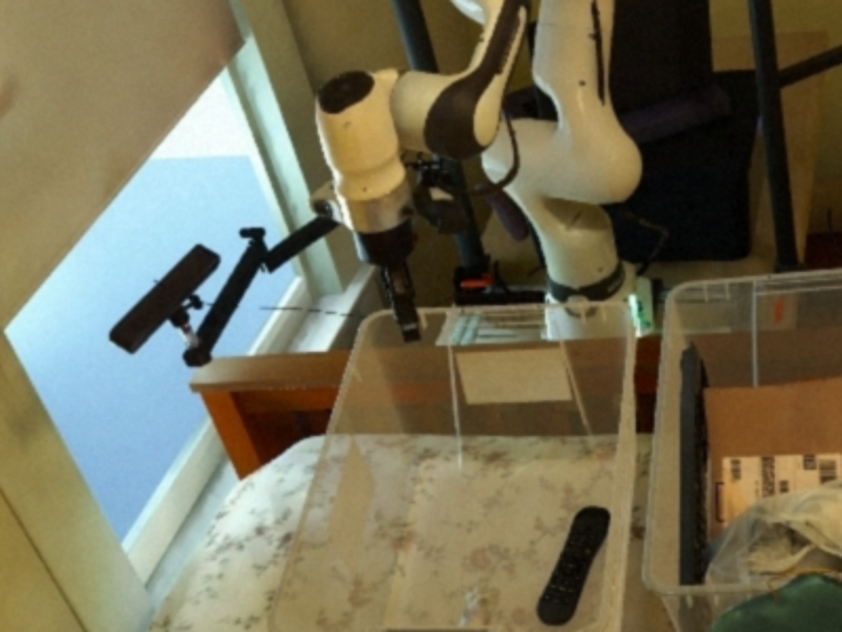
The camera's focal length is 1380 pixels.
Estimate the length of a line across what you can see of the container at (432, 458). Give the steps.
Actual size ≈ 40.2 cm
Edge pixels: (305, 499), (629, 528)
Size in the image = √((629 - 305)² + (528 - 499)²) = 325 px
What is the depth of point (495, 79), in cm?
166.4
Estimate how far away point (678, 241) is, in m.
2.411
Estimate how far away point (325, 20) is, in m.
2.743
